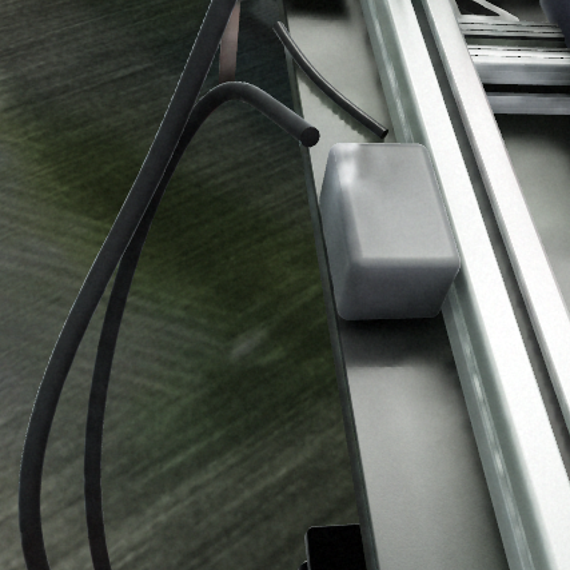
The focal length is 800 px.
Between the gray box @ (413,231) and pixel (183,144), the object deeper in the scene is pixel (183,144).
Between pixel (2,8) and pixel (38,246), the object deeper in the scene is pixel (2,8).
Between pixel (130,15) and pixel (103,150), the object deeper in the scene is pixel (130,15).
